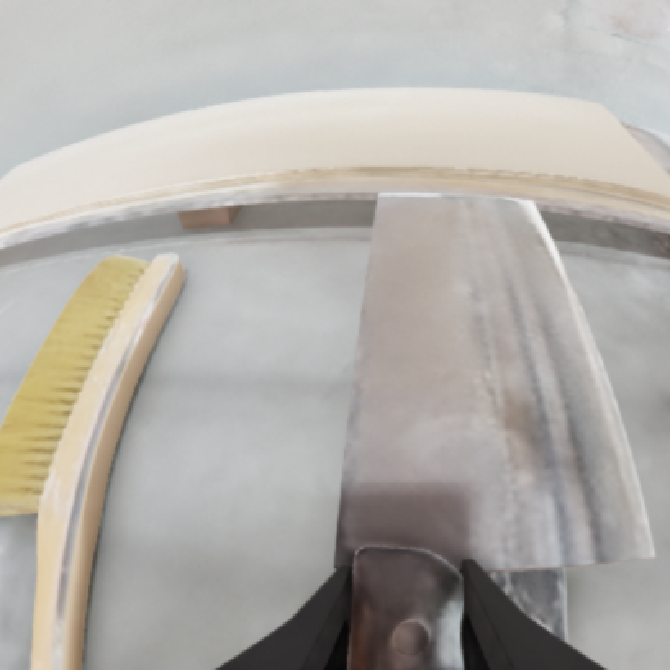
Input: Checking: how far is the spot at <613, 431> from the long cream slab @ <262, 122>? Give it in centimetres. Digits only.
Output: 42.4
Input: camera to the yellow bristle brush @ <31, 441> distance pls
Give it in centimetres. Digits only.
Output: 21.3
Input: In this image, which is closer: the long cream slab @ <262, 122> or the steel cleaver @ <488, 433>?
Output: steel cleaver
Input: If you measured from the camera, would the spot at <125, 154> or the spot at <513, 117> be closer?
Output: spot at <513, 117>
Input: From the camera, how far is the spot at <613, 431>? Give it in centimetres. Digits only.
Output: 11.8
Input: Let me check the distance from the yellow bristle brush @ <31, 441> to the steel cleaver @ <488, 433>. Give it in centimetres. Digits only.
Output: 25.3
